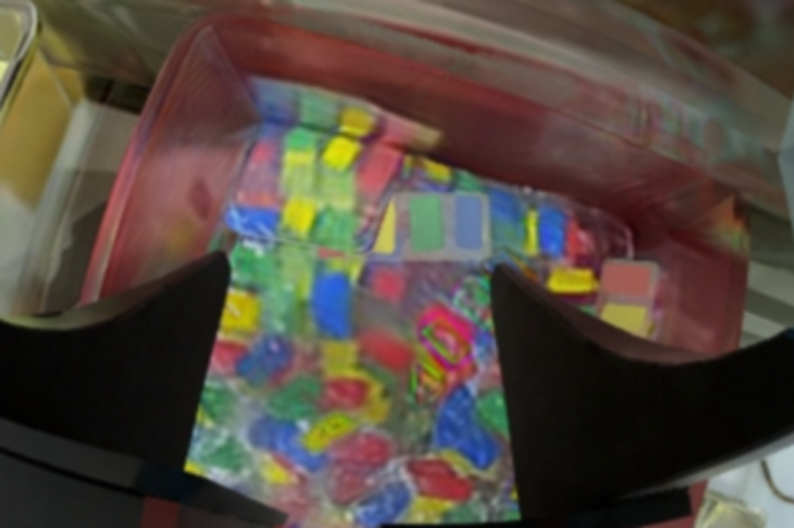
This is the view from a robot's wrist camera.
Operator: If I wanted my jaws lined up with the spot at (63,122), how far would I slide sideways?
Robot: left: 13.6 cm
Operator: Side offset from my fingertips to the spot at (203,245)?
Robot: left: 5.7 cm
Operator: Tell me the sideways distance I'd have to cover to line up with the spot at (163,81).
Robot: left: 6.0 cm
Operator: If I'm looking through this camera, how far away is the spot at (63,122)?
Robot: ~17.6 cm
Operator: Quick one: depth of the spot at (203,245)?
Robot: ~16.1 cm
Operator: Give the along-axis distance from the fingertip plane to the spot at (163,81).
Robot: ~2.7 cm
